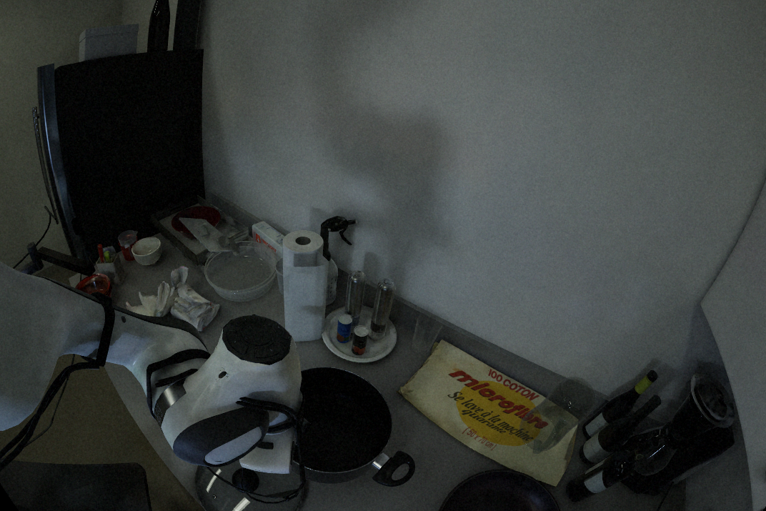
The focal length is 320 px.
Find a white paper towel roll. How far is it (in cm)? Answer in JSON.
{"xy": [302, 282], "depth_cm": 76.8}
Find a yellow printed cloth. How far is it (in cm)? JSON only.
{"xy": [446, 383], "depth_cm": 83.1}
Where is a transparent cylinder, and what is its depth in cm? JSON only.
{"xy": [383, 287], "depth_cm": 83.2}
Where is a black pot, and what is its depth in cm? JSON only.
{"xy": [336, 444], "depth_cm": 57.1}
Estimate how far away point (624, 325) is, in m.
0.634
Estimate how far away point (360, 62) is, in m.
0.738
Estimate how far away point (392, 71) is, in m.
0.706
